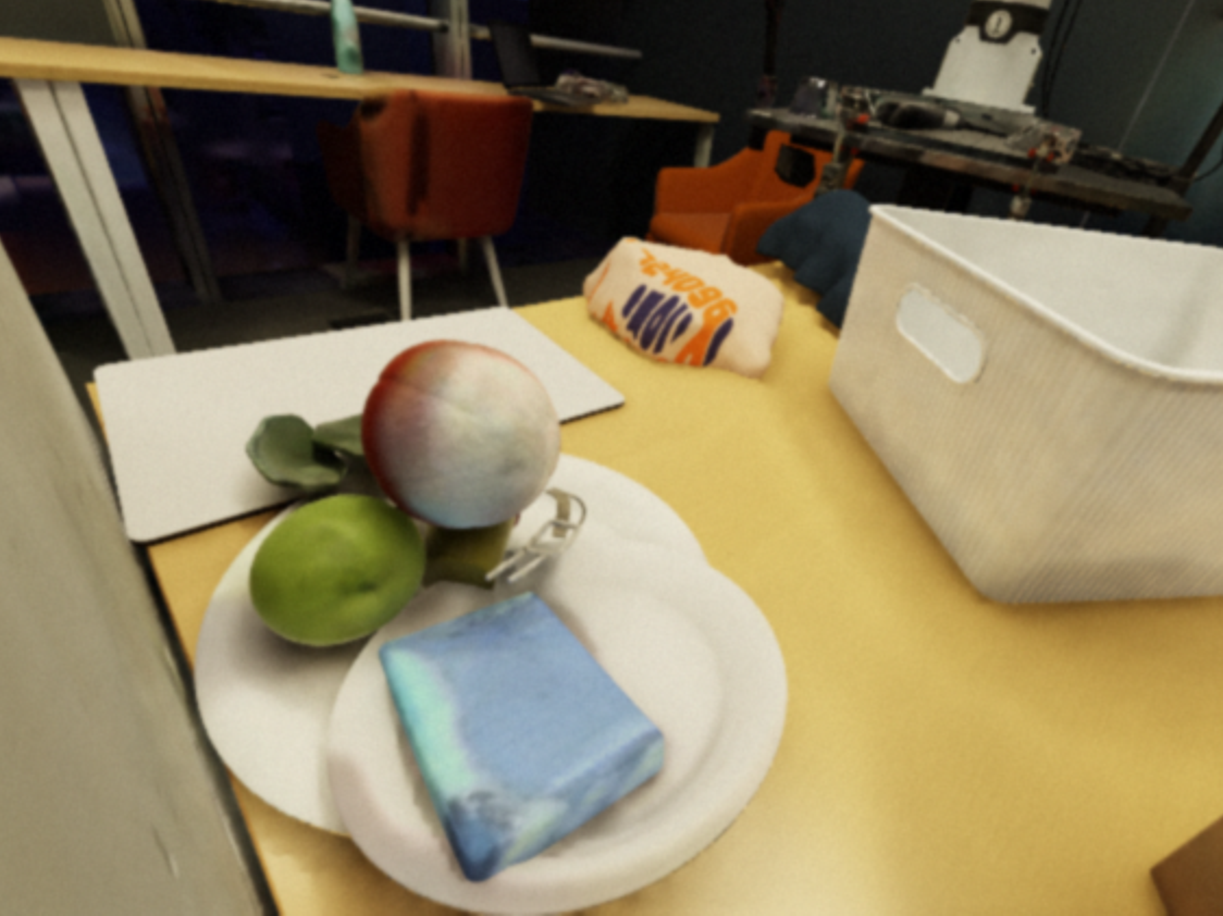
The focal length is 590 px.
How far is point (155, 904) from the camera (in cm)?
9.0
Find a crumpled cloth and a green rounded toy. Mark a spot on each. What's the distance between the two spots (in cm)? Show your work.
Crumpled cloth: pixel (651, 296), depth ≈ 54.8 cm
Green rounded toy: pixel (347, 538), depth ≈ 23.1 cm
Gap in the image plane ≈ 20.1 cm
Depth gap = 54.8 - 23.1 = 31.7 cm
Total distance = √(gap in the image plane² + depth gap²) = √(20.1² + 31.7²) = 37.5 cm
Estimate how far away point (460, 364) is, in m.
0.238
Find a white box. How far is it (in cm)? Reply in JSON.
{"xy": [1026, 418], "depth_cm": 31.5}
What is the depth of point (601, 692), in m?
0.224
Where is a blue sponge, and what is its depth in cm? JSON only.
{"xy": [477, 721], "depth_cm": 20.8}
